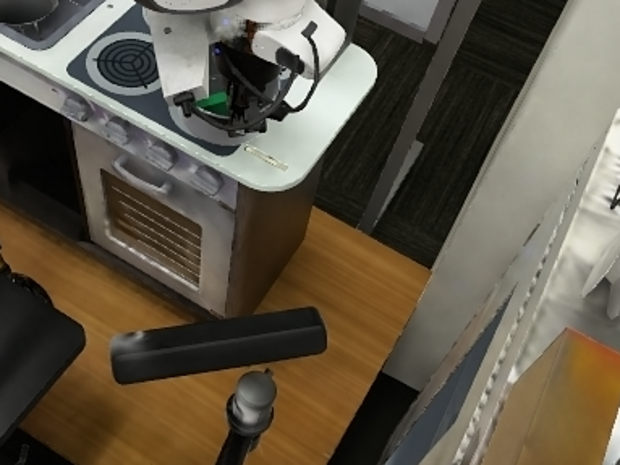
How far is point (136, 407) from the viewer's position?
1355 millimetres

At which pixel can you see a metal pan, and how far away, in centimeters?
[16, 4], 119.9 centimeters

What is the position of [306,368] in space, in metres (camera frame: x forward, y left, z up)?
(1.438, 0.006, -0.246)

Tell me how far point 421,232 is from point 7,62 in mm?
1193

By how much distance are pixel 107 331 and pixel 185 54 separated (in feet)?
2.61

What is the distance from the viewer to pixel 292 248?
4.983 feet

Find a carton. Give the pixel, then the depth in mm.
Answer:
(551, 451), 516 mm

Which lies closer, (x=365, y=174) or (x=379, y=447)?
(x=379, y=447)

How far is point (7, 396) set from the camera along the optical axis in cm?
92.3

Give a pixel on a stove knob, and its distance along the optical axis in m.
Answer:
[78, 104], 1.071 m

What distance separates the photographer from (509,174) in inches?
45.98

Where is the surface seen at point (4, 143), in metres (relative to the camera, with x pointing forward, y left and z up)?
(1.523, 0.589, 0.171)

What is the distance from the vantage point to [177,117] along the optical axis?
1032 millimetres

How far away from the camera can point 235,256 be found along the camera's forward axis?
116.6 centimetres

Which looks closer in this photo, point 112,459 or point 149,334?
point 149,334

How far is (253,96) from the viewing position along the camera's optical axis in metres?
0.83

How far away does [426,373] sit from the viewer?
171.8 cm

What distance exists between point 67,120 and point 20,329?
1.093 ft

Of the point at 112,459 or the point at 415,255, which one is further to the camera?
the point at 415,255

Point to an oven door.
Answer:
[183,258]

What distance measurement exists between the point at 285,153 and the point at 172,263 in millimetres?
391
